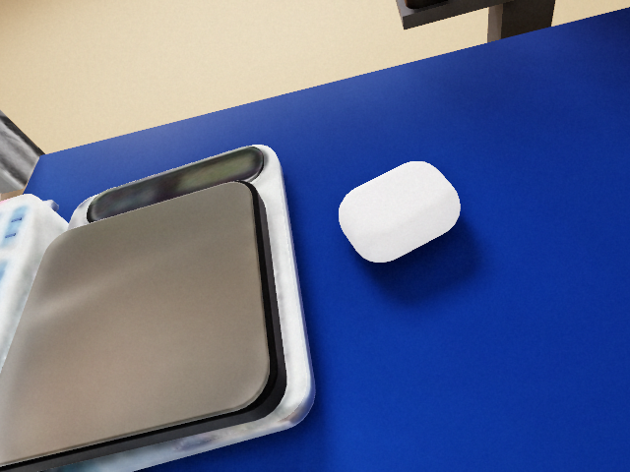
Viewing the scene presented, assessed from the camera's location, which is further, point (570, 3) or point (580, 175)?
point (570, 3)

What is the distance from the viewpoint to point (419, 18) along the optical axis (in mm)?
367

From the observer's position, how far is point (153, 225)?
0.251m

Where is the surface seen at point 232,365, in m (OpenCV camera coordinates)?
(-0.035, 0.055, 0.189)

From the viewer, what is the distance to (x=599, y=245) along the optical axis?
0.216 m

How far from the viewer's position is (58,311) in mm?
233

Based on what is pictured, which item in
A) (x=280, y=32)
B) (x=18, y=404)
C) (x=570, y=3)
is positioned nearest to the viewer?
(x=18, y=404)

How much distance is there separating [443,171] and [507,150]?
0.123ft

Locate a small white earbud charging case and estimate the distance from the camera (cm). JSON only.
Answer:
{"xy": [411, 189], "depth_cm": 23.4}

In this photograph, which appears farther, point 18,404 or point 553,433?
point 18,404

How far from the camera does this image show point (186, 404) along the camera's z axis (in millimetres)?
184

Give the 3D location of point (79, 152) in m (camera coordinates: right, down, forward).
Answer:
(-0.204, -0.072, 0.380)

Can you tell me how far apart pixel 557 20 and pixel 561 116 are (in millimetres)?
1515

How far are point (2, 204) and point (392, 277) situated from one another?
0.259 meters

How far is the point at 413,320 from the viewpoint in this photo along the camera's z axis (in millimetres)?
218

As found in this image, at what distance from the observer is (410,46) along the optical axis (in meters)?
1.607

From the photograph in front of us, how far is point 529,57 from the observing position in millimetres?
303

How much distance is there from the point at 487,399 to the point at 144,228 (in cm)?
19.5

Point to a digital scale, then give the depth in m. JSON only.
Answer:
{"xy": [211, 306], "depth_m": 0.209}
